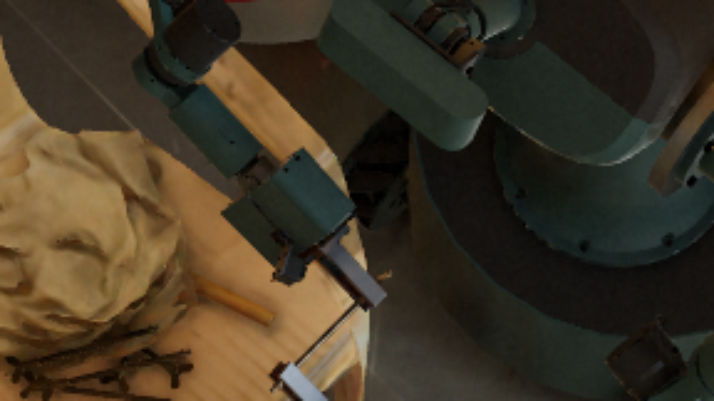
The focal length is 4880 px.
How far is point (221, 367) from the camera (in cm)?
481.0
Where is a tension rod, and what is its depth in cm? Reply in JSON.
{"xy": [35, 362], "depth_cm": 480.5}
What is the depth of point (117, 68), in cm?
533.3
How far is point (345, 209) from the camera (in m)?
4.404
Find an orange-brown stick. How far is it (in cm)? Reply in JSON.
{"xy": [197, 280], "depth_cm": 482.0}
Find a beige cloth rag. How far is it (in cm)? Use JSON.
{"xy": [38, 256], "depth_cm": 481.1}
